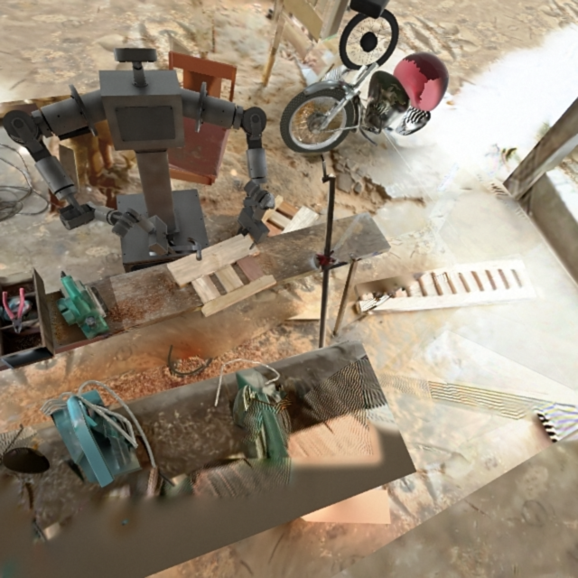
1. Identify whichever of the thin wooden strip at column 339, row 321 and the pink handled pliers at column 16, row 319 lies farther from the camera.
The thin wooden strip.
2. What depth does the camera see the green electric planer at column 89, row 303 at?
6.0 ft.
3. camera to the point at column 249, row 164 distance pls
6.7 ft.
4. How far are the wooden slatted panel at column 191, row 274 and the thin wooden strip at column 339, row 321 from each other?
3.6 ft.
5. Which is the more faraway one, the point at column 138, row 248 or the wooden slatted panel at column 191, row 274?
The point at column 138, row 248.
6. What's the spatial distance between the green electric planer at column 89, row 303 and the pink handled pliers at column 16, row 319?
0.9 ft.
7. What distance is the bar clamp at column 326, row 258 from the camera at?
7.3 ft.
